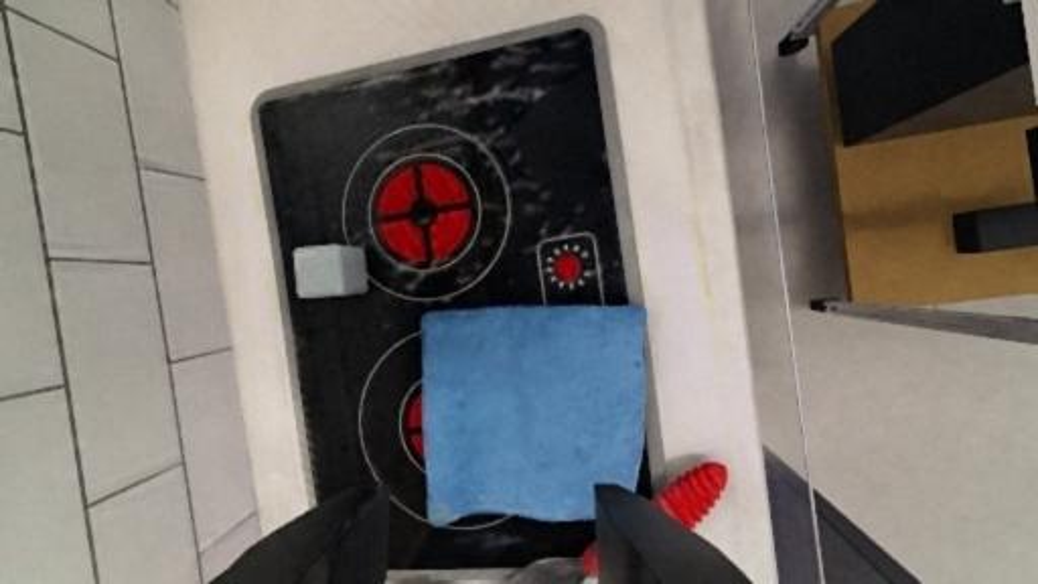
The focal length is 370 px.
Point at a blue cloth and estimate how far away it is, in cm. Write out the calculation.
Pixel: (532, 424)
Edge pixels: (422, 415), (644, 415)
Span in the image = 644 - 422 = 222 px
Real span: about 11.0 cm
Distance from the camera = focal length * real span / span in the image = 370 * 11.0 / 222 = 18.3 cm
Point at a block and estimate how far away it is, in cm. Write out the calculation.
Pixel: (339, 270)
Edge pixels: (328, 245), (333, 295)
Span in the image = sqrt((333 - 328)^2 + (295 - 245)^2) = 50 px
Real span: about 2.4 cm
Distance from the camera = focal length * real span / span in the image = 370 * 2.4 / 50 = 17.8 cm
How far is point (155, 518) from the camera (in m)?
0.17
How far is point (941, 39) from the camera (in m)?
0.40
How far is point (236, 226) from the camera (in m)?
0.21
